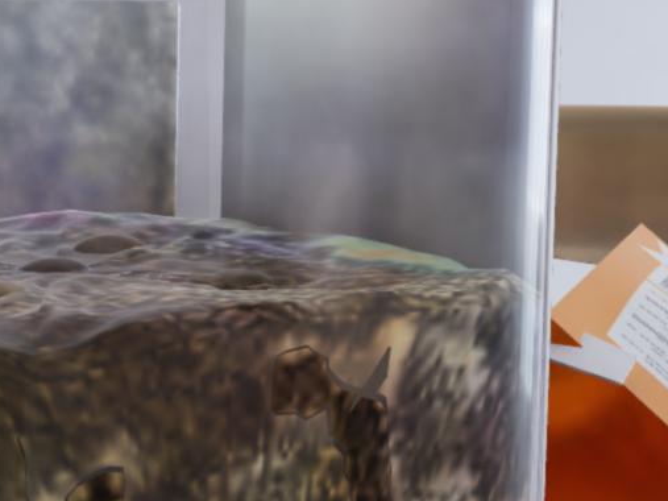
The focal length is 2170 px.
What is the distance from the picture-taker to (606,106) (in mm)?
805

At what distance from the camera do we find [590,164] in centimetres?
79.8

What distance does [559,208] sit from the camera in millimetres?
803

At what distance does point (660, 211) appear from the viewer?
30.73 inches

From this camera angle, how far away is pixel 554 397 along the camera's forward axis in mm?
415

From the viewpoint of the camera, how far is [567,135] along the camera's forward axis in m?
0.805

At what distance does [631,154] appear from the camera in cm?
79.0

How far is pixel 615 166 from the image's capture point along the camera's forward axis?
79.3cm
